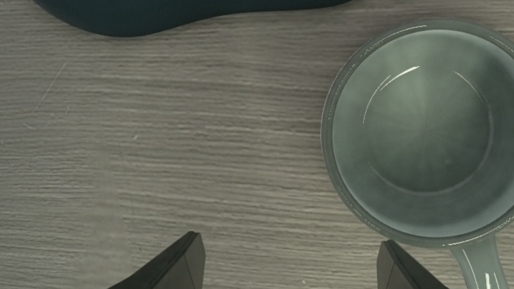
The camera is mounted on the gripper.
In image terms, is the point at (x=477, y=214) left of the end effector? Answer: nope
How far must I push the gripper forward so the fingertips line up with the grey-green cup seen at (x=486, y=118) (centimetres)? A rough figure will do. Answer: Around 11 cm to go.
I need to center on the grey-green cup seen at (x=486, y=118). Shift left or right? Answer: Should be right.
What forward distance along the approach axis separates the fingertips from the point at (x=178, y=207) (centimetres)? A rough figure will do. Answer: 10 cm in the pointing direction.
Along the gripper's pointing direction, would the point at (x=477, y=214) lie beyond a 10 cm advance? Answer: nope
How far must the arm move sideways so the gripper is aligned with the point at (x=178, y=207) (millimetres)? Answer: Roughly 69 mm to the left.
